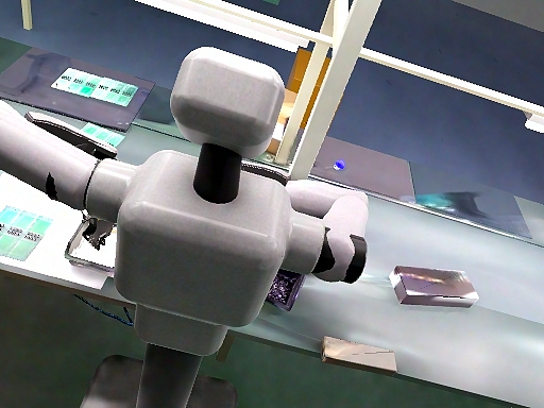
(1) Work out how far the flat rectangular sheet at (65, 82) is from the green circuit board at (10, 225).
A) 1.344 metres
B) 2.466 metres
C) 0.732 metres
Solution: C)
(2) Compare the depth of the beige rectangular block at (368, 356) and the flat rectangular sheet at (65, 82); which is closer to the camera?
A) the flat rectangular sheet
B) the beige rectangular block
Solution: B)
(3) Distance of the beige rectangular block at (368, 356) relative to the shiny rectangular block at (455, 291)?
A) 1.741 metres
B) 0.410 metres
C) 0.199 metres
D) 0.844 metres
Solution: B)
